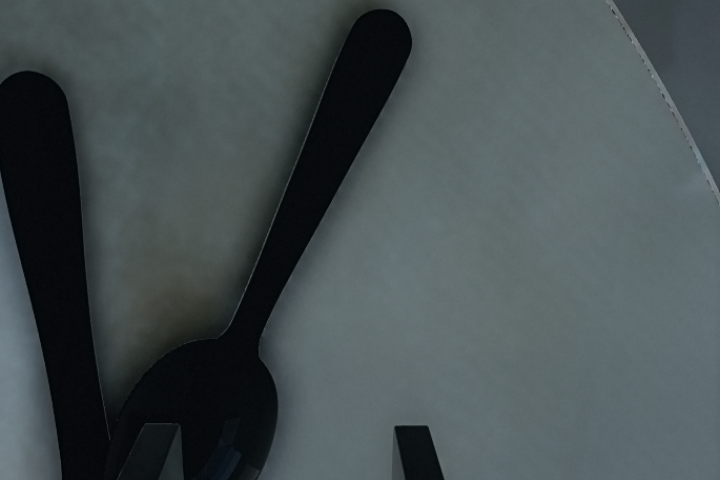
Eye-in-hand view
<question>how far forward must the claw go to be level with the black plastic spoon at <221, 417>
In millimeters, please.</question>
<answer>around 24 mm</answer>
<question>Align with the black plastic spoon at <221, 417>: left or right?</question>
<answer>left</answer>
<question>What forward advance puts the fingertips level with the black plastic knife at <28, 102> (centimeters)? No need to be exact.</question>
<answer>around 6 cm</answer>
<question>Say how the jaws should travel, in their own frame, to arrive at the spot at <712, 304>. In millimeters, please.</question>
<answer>right: 120 mm, up: 10 mm, forward: 67 mm</answer>
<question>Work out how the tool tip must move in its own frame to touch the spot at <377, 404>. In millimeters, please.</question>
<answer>right: 22 mm, down: 11 mm, forward: 46 mm</answer>
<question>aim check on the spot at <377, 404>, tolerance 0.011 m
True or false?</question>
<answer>false</answer>
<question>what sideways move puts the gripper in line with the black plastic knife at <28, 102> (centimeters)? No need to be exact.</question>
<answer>left: 7 cm</answer>
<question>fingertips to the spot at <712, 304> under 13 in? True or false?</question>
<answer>true</answer>
